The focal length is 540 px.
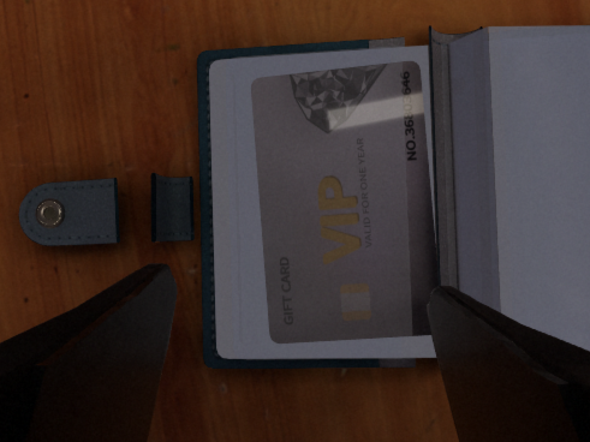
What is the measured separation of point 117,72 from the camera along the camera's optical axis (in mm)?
184

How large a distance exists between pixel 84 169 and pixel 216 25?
67mm

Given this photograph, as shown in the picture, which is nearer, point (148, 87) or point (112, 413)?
point (112, 413)

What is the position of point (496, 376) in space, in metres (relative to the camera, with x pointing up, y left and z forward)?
(-0.030, -0.039, 0.102)

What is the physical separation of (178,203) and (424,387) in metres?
0.099

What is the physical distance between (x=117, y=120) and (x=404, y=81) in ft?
0.318

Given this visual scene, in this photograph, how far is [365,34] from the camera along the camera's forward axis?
0.175m

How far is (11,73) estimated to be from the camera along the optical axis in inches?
7.42

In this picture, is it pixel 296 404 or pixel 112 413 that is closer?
pixel 112 413

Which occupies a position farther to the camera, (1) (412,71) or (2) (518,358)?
(1) (412,71)

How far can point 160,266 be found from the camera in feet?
0.471

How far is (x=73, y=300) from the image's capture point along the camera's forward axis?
18.4cm

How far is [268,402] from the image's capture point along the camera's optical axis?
0.575 ft

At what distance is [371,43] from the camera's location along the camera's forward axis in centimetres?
17.2

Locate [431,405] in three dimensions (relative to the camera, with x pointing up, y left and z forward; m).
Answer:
(-0.058, -0.043, 0.169)

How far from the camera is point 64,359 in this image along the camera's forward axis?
3.45 inches

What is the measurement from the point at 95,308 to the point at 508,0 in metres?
0.152
